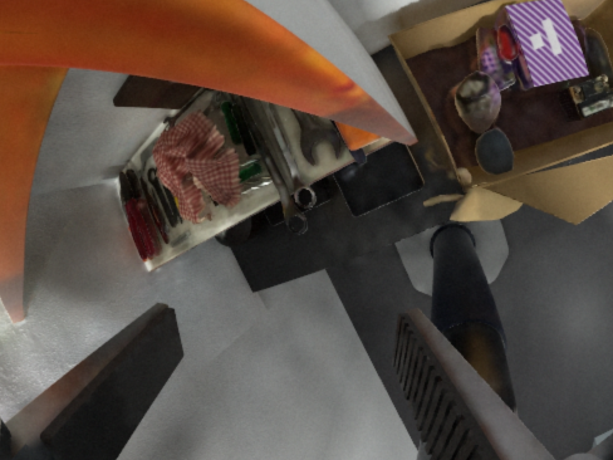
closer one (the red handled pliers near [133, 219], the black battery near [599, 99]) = The black battery.
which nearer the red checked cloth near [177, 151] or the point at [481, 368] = The point at [481, 368].
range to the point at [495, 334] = 18 in.
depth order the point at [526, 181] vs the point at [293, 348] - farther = The point at [293, 348].
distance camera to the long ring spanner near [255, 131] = 17 in.
